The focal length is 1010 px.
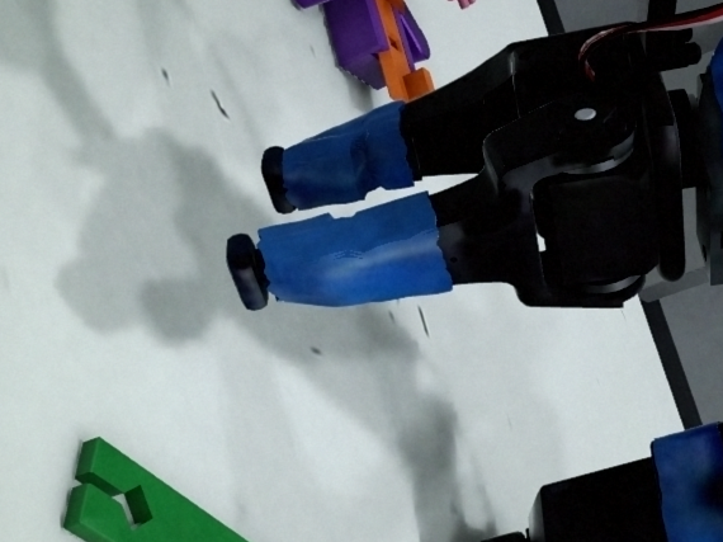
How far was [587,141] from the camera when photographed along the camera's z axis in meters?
0.208

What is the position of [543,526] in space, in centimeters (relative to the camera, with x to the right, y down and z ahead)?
(6.9, 9.6, 38.1)

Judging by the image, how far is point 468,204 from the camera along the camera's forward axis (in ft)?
0.735

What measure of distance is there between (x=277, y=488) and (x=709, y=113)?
17.5cm

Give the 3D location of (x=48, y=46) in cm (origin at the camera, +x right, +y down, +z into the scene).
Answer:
(-9.2, -6.6, 29.5)

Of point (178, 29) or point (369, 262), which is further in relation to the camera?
point (178, 29)

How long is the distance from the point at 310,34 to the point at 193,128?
148 mm

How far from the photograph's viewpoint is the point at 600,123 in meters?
0.211

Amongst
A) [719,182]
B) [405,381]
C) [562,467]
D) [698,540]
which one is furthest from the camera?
[562,467]

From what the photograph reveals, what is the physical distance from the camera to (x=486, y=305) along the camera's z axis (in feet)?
1.883

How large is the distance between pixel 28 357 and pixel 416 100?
0.388 ft

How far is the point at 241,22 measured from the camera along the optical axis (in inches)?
16.48

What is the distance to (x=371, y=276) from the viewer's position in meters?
0.227

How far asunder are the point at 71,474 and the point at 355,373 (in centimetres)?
16.9

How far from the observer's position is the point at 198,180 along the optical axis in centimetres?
34.3

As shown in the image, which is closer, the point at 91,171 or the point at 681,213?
the point at 681,213

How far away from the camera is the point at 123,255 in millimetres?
291
